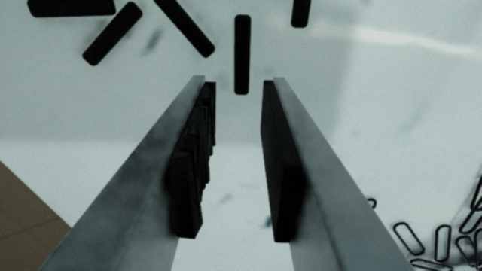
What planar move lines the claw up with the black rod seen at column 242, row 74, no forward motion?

right by 0.1 cm; up by 0.9 cm

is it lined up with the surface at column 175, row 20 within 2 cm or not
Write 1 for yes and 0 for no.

0

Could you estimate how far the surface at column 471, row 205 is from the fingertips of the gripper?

about 11.9 cm

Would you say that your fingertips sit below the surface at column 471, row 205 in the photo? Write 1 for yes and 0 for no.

0

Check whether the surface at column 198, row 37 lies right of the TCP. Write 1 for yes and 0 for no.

0

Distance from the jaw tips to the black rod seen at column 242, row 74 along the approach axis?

about 0.6 cm

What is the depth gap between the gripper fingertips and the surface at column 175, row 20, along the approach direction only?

about 0.6 cm

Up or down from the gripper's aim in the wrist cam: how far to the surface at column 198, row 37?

up by 2.1 cm

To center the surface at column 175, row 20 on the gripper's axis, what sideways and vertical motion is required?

left by 1.9 cm; up by 2.6 cm

